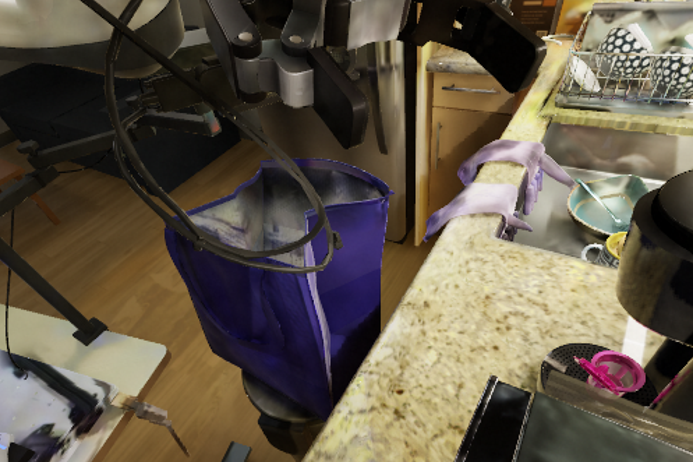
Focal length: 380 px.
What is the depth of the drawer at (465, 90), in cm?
134.2
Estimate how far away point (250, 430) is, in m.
1.425
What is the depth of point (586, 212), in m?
0.893
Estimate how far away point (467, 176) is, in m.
0.933
